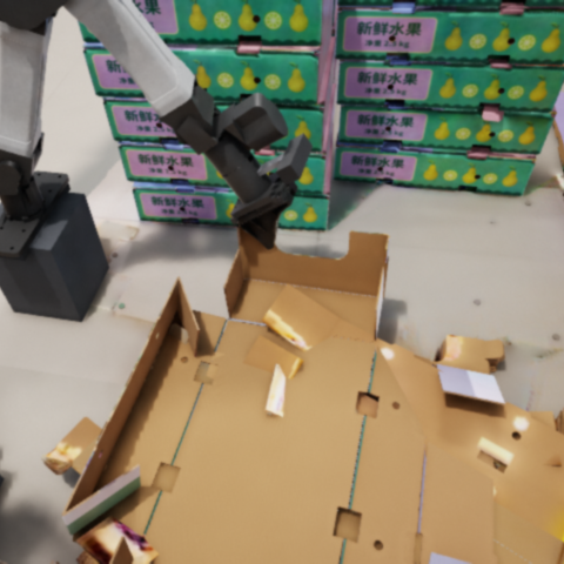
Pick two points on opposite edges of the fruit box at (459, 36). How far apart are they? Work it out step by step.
Real span ≈ 9.3 cm
Edges: (459, 62), (460, 7)
Apparent span = sqrt((460 - 459)^2 + (62 - 7)^2) = 55 px
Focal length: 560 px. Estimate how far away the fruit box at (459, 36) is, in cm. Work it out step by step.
Distance from the camera = focal length * real span / apparent span = 560 * 9.3 / 55 = 94.7 cm
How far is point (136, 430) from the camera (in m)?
0.817
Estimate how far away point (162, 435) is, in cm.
81.3
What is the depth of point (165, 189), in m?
1.134
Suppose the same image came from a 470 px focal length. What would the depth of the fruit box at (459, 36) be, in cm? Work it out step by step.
Distance from the camera = focal length * real span / apparent span = 470 * 9.3 / 55 = 79.5 cm
